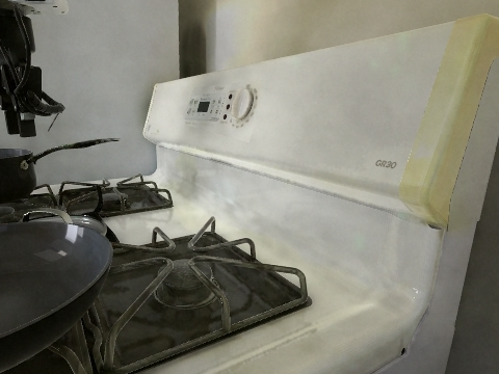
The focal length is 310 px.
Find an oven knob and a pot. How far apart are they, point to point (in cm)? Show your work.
Oven knob: at (242, 109), depth ≈ 48.4 cm
Pot: at (10, 166), depth ≈ 55.1 cm
Difference across the image ≈ 41.2 cm
Depth difference = 55.1 - 48.4 = 6.7 cm
Total distance = √(difference across the image² + depth difference²) = √(41.2² + 6.7²) = 41.7 cm
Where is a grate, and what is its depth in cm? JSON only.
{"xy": [303, 281], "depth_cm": 33.3}
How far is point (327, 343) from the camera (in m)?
0.261
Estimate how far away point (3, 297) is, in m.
0.279
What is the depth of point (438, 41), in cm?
26.6
